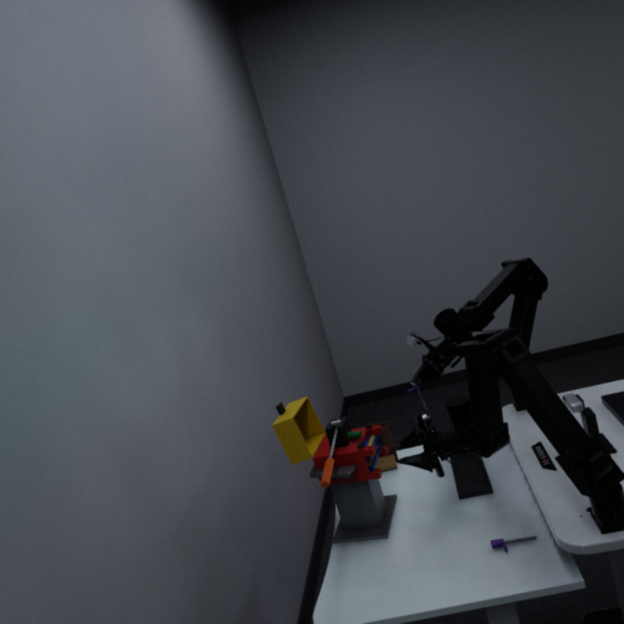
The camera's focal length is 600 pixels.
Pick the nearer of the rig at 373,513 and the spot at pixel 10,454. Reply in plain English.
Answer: Closer: the spot at pixel 10,454
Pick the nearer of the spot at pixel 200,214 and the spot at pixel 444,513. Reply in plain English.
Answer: Closer: the spot at pixel 444,513
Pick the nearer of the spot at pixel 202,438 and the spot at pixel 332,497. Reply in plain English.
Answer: Closer: the spot at pixel 202,438
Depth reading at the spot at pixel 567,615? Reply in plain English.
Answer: The depth is 1.91 meters.
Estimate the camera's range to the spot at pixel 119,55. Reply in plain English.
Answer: Roughly 1.85 meters.
